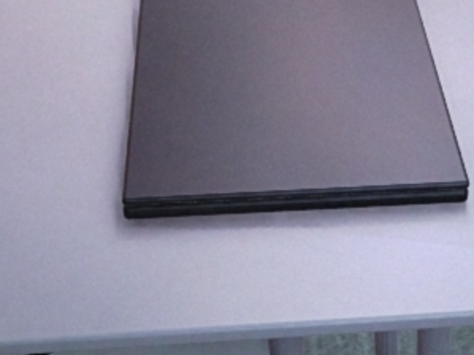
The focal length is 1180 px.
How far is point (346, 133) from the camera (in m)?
0.83
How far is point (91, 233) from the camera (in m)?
0.76
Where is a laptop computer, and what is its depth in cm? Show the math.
Location: (210, 121)
Edges: (131, 92), (438, 76)
Size in the image = √((438 - 131)² + (92 - 76)²) = 307 px
Physical size ≈ 22.9 cm
Distance from the camera = focal length × physical size / size in the image = 1180 × 22.9 / 307 = 88.0 cm
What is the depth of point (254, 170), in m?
0.79
